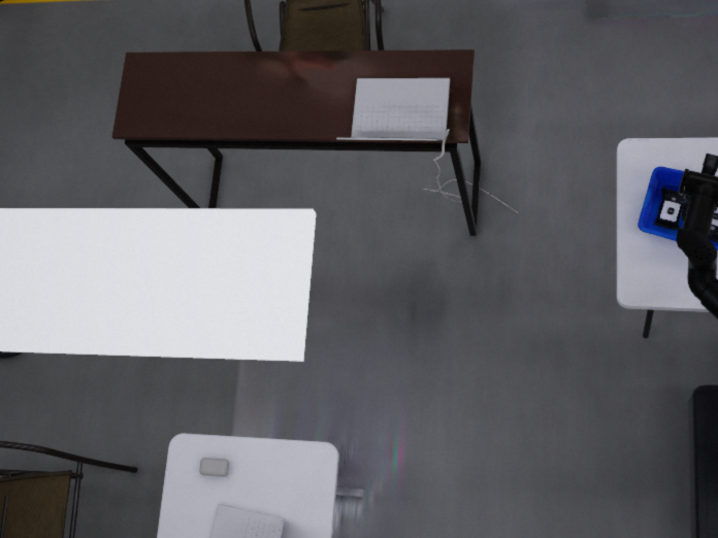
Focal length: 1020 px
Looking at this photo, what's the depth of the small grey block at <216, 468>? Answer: around 3.44 meters
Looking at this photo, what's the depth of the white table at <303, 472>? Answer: around 3.41 meters
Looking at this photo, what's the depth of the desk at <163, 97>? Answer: around 3.68 meters
